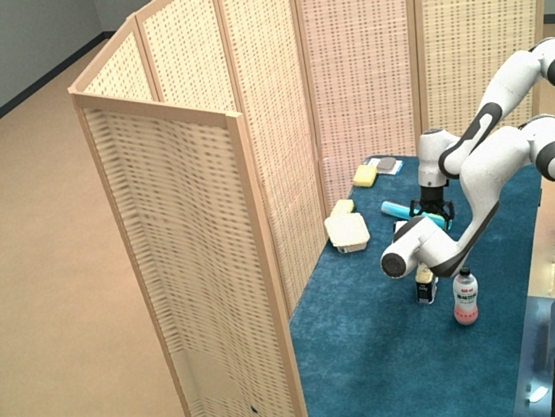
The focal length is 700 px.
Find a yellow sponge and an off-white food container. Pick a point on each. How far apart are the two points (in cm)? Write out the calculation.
Yellow sponge: at (366, 179), depth ≈ 285.0 cm
Off-white food container: at (341, 234), depth ≈ 254.2 cm
Difference in the image plane ≈ 25.1 cm
Depth difference = 285.0 − 254.2 = 30.8 cm
Straight-line distance = √(difference in the image plane² + depth difference²) = √(25.1² + 30.8²) = 39.7 cm
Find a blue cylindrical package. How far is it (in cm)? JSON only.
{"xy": [401, 209], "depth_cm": 262.2}
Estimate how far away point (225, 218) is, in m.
1.573
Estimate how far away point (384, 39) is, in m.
3.000
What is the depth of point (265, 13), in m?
2.725
